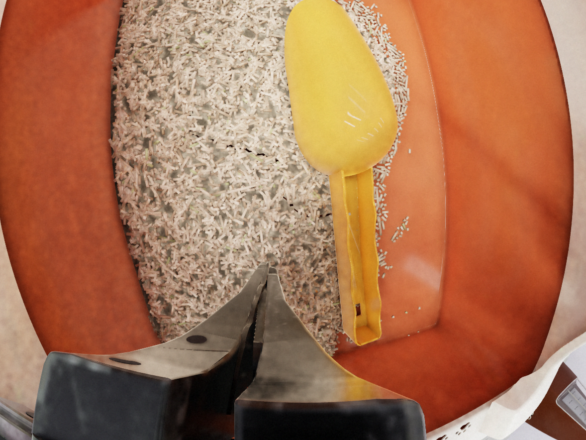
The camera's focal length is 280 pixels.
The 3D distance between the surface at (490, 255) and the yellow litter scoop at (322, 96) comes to 15.3 centimeters.
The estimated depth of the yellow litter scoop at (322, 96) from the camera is 13.1 centimeters.
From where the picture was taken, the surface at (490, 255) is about 16.2 centimeters away.
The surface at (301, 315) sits 18.4 centimeters from the camera.
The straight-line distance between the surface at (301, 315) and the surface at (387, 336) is 8.4 centimeters.
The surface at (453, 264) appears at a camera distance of 19.9 centimeters.
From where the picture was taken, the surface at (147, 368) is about 3.2 centimeters away.
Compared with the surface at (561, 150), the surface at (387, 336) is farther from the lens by 11.3 centimeters.
